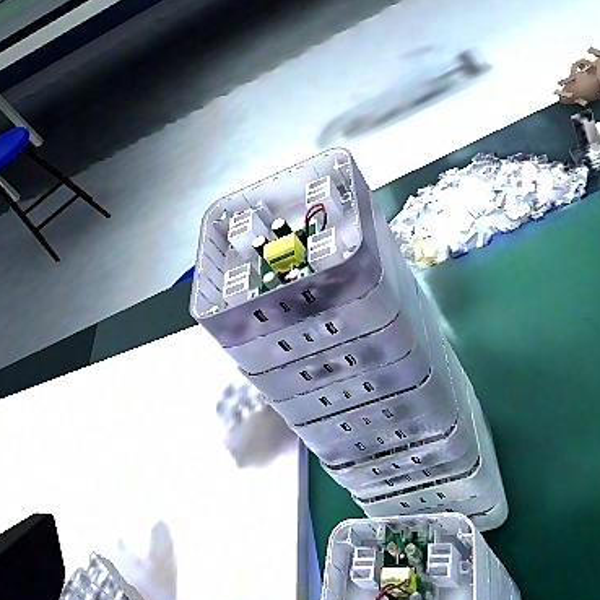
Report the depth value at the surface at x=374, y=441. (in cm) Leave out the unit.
38.9
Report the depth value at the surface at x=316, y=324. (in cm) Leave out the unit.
31.6
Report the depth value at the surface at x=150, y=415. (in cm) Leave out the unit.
69.7
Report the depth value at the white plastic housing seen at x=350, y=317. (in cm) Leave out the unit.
31.4
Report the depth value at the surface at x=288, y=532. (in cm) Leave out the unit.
52.8
